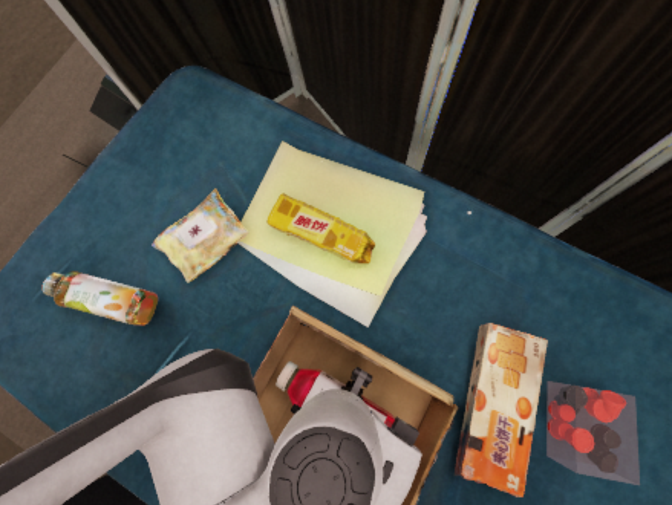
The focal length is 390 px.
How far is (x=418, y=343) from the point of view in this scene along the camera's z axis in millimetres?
657

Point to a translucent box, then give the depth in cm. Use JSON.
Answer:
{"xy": [600, 446], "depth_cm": 53.1}

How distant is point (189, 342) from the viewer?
2.230ft

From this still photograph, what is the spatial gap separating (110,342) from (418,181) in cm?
62.0

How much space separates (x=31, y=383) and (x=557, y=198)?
1.260 meters

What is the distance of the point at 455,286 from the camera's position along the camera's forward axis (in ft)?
2.212

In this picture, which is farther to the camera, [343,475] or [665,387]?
[665,387]

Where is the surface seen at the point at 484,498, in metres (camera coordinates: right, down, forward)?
(0.220, 0.361, 0.602)

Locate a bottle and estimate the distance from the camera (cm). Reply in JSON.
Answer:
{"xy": [88, 293], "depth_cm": 64.4}

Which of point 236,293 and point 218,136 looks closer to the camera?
point 236,293

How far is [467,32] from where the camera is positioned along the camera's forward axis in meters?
0.531

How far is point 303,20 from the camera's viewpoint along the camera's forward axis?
1.010 m

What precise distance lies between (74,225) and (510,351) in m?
0.804

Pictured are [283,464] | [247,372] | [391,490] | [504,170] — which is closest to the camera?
[283,464]

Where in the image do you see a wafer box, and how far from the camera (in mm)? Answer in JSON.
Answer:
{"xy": [510, 429], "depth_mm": 572}

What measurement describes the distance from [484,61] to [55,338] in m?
0.877

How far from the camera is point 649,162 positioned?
83.6cm

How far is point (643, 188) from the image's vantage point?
88.8 centimetres

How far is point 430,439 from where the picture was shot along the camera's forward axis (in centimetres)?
54.3

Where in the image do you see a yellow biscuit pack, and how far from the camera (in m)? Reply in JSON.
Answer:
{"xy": [309, 216], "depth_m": 0.658}

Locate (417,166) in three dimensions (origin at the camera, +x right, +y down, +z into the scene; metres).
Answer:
(0.219, -0.238, 1.030)
